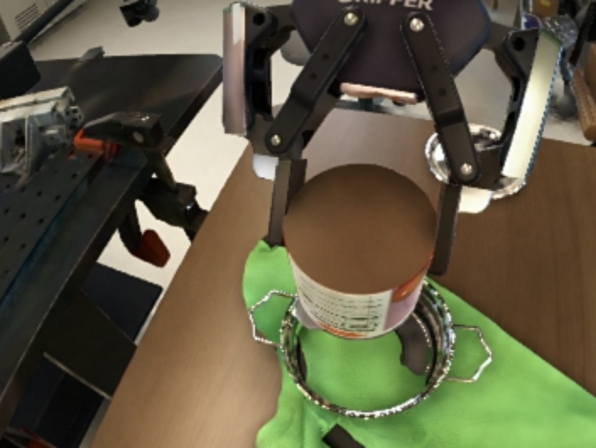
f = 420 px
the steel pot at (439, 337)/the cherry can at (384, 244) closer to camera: cherry can
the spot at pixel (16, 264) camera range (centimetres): 26.7
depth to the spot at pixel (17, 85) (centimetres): 38.8
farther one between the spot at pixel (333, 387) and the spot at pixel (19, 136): spot at pixel (19, 136)
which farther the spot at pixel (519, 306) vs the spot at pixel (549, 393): spot at pixel (519, 306)
